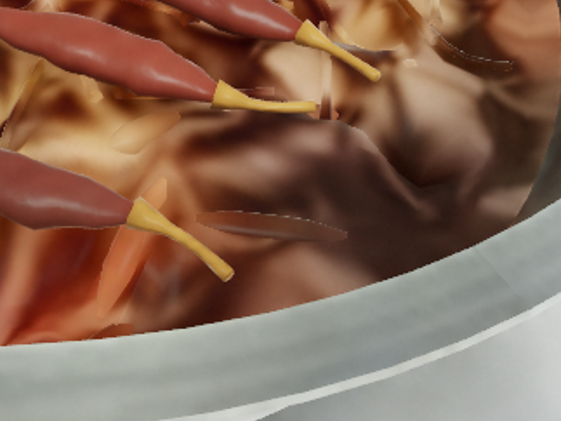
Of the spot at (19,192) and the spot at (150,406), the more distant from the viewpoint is the spot at (19,192).
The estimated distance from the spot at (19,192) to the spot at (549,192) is 7.5 centimetres.
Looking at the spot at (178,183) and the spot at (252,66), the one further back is the spot at (252,66).
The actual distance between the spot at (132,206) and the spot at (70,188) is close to 0.9 centimetres.
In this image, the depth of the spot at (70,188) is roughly 11.9 centimetres.
